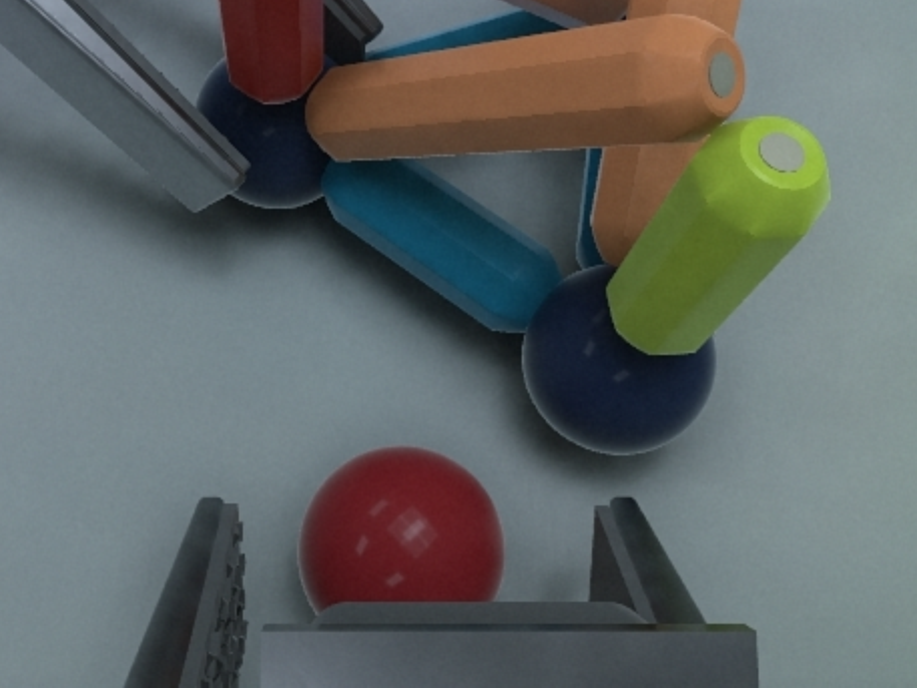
Input: Could you say whether the blue stick at column 430, row 229 or the red stick at column 257, row 39 is closer to the end effector tips? Tell me briefly.
Output: The blue stick is the nearer one.
Input: How far would my fingertips travel in a straight line to get to point column 727, row 448 (centimetres)? Tell me briefly.
Output: About 7.0 centimeters straight-line.
Input: How far to the side of the end effector does the orange stick at column 506, row 83 lie (centimetres)? Tell me briefly.
Output: Looks like 1.3 centimeters right.
Input: Based on this wrist cam shot, is point column 189, row 11 left of where the TCP is now? True or false?
Output: true
Input: What's the z-distance of the orange stick at column 506, row 83 from the camera (centimetres)? Tell me briefly.
Output: Approximately 16.1 centimeters.
